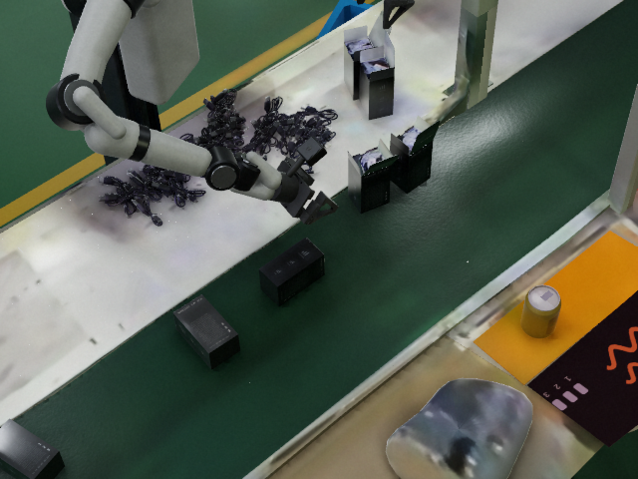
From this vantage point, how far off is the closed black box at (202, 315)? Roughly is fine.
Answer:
approx. 7 feet
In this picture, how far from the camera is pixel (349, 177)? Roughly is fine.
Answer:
approx. 8 feet
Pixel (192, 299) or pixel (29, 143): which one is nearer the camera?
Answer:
pixel (192, 299)
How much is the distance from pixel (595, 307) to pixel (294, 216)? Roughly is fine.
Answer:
approx. 2 feet
